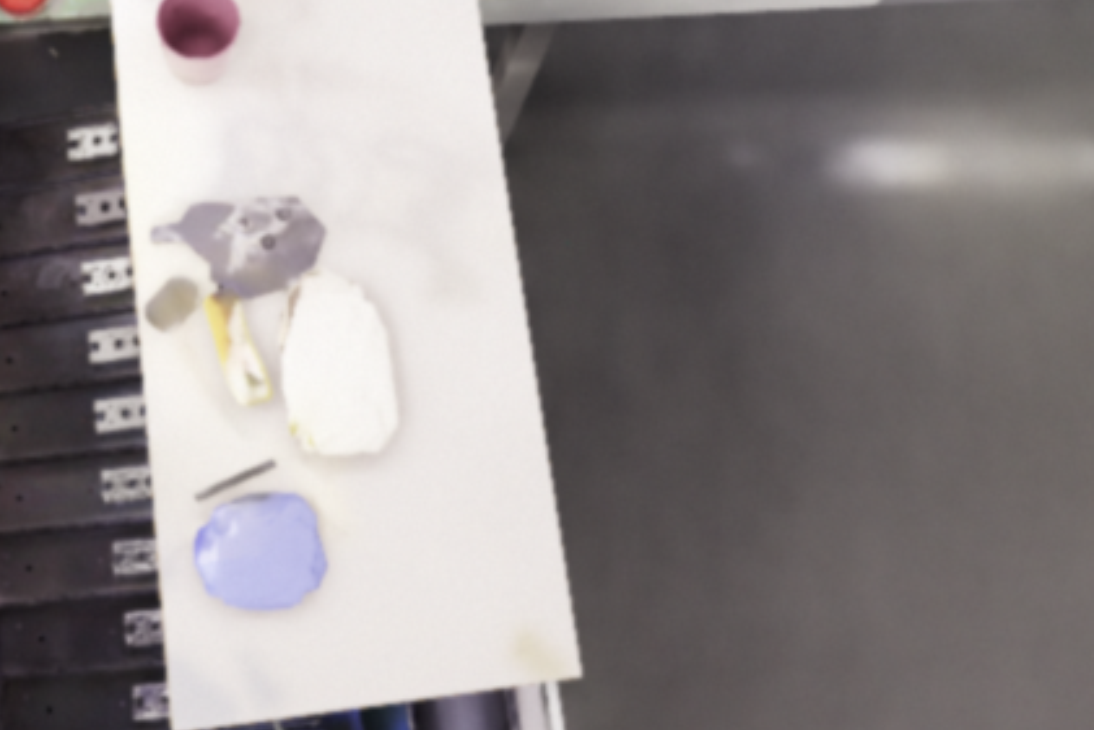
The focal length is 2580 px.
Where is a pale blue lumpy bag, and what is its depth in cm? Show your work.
Location: (245, 533)
Opposite edges: (194, 550), (322, 550)
Size in the image = 322 − 194 = 128 px
Actual size ≈ 10.9 cm
Distance = focal length × actual size / size in the image = 2580 × 10.9 / 128 = 219.7 cm
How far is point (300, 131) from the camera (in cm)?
233.8
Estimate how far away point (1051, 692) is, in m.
3.544
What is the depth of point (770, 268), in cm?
367.2
